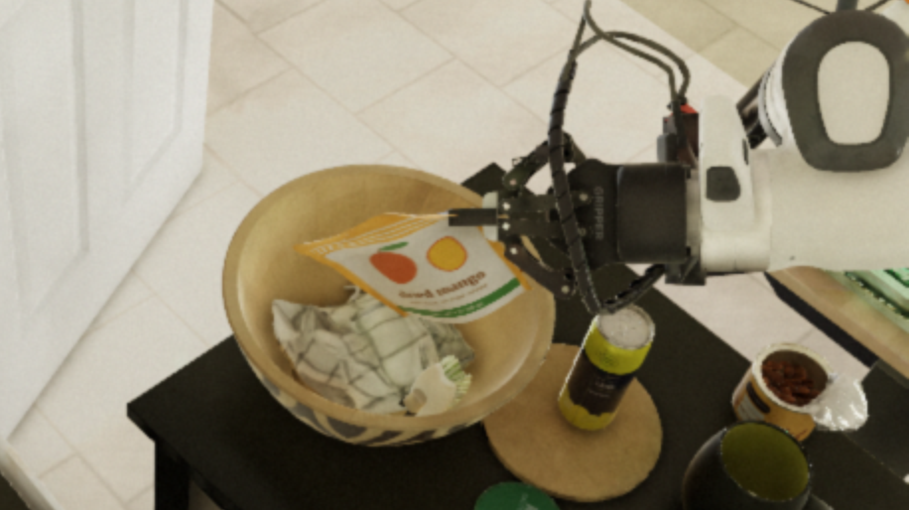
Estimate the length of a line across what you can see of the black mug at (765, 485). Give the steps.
Real span: about 11.2 cm
Edge pixels: (683, 485), (811, 485)
Span in the image = 811 - 683 = 128 px
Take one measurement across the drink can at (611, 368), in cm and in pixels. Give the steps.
Real span: about 5.5 cm
Edge pixels: (579, 352), (632, 379)
Span in the image = sqrt((632 - 579)^2 + (379 - 352)^2) = 59 px
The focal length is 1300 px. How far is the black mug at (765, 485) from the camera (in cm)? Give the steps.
Depth = focal length * real span / span in the image = 1300 * 11.2 / 128 = 113.7 cm
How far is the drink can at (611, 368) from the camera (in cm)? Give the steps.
Depth = focal length * real span / span in the image = 1300 * 5.5 / 59 = 121.2 cm
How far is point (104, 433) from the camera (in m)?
2.118
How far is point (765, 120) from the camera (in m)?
1.003
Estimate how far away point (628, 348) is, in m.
1.184
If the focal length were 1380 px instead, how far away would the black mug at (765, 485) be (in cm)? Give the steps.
Depth = focal length * real span / span in the image = 1380 * 11.2 / 128 = 120.7 cm
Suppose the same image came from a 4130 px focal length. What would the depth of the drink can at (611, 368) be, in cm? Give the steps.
Depth = focal length * real span / span in the image = 4130 * 5.5 / 59 = 385.0 cm
